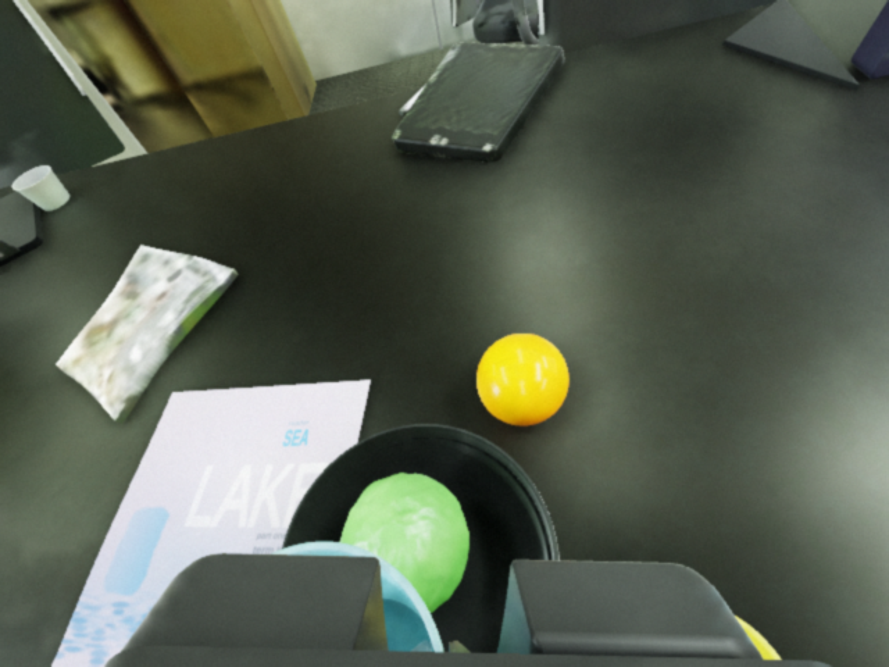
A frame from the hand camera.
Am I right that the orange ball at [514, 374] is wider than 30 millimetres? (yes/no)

Yes

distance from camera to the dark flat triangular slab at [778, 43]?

About 65.0 centimetres

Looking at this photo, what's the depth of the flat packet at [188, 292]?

About 58.0 centimetres

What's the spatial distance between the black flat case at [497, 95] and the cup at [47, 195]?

About 75.9 centimetres

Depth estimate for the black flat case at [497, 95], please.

About 69.5 centimetres

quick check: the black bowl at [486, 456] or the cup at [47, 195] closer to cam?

The black bowl

